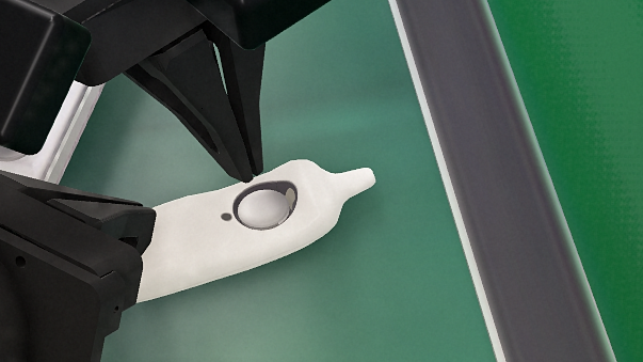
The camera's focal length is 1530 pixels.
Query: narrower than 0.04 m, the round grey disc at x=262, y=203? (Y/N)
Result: Y
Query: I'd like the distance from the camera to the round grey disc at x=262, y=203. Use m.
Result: around 0.594 m
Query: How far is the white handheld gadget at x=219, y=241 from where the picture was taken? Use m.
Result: around 0.579 m
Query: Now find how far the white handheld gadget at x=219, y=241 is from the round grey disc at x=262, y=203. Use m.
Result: around 0.025 m
